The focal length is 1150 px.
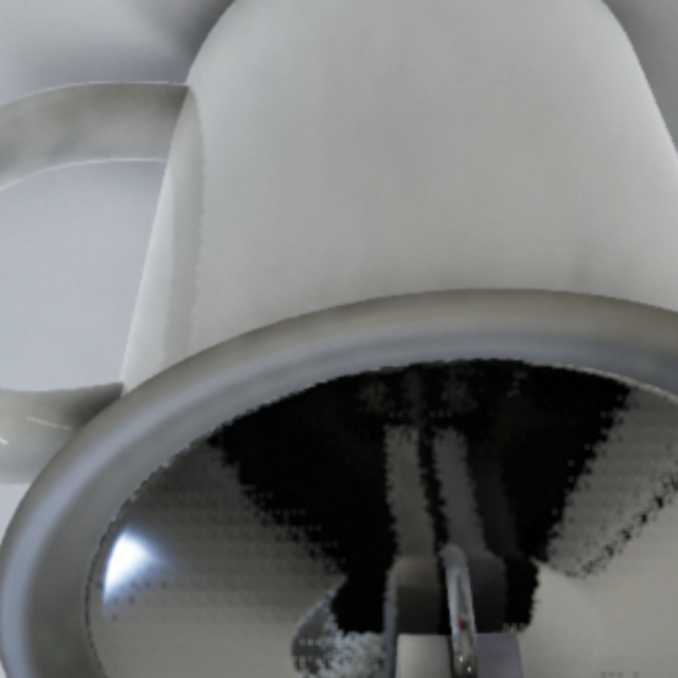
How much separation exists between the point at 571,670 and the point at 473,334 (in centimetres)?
5.2

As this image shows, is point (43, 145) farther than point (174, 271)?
Yes

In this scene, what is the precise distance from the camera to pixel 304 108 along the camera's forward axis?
141 millimetres

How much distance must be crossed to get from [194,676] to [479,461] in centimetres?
4.6

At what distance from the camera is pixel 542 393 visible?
0.107m

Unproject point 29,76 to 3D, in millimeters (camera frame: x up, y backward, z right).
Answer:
(45, -198, -53)

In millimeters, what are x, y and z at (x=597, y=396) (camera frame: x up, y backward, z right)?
(-5, -108, 24)

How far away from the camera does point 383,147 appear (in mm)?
128

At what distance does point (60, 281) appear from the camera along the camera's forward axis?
226 mm

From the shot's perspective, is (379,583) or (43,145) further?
(43,145)

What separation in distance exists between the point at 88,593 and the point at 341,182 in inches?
2.06

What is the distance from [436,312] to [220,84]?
80mm

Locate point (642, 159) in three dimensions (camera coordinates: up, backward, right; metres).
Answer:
(0.022, -0.140, 0.037)

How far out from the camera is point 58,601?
0.122m

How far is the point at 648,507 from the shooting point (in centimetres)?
11.6

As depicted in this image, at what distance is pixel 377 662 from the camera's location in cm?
12.8

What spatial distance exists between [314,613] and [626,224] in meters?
0.053

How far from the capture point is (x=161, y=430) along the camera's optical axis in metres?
0.104

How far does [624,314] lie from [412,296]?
1.8cm

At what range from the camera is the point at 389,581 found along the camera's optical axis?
0.390 ft
